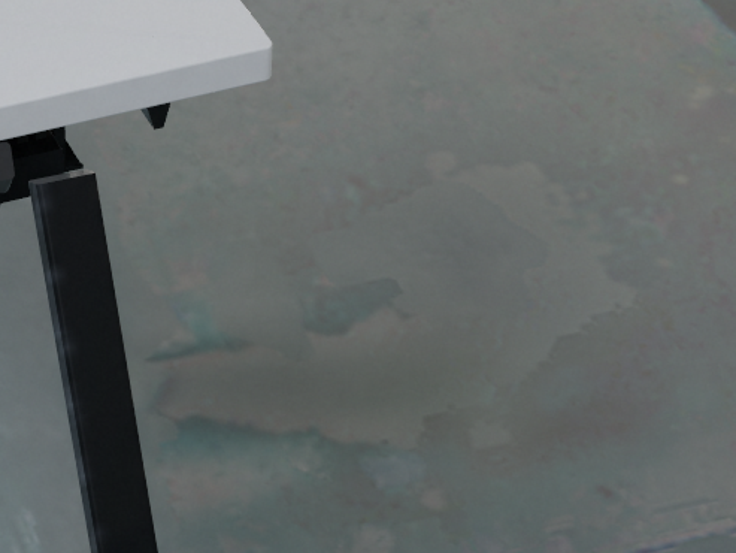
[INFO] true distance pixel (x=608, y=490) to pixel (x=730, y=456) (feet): 0.4
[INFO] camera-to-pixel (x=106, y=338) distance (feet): 6.1
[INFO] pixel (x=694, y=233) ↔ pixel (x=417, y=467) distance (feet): 1.4
